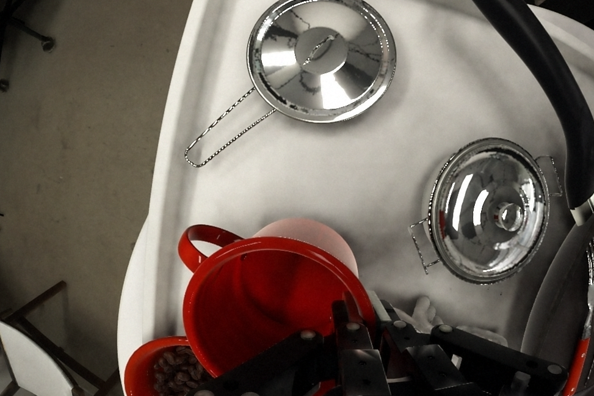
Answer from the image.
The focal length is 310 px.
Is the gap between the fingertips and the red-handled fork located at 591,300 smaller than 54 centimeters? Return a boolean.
true
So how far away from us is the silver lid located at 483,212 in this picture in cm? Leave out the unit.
16.6
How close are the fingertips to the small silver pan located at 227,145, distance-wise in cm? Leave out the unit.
13.2
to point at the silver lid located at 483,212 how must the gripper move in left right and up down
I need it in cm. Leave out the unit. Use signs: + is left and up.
(-8.2, 5.0)
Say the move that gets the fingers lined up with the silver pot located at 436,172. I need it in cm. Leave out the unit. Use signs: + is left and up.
(-6.4, 7.2)
